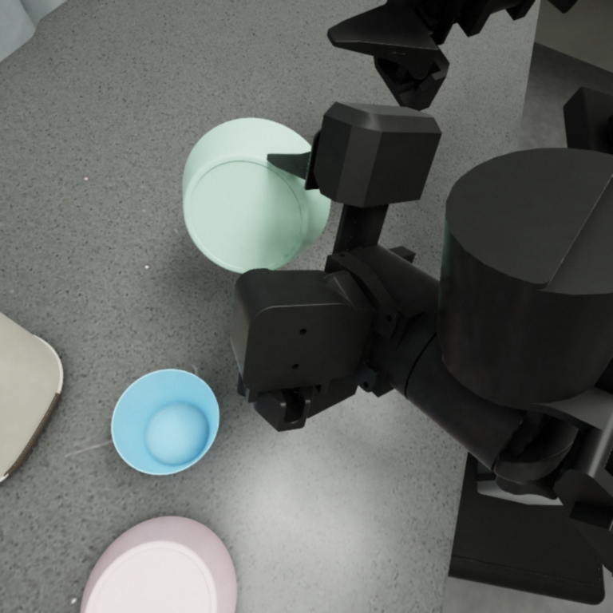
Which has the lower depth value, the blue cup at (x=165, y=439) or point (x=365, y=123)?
point (x=365, y=123)
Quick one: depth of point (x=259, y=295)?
0.177 meters
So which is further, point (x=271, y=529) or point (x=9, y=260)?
point (x=9, y=260)
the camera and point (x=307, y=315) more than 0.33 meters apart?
no
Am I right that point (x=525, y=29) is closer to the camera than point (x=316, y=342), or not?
no
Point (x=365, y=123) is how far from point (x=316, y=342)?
0.095 meters
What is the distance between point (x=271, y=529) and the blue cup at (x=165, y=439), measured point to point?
0.119 meters
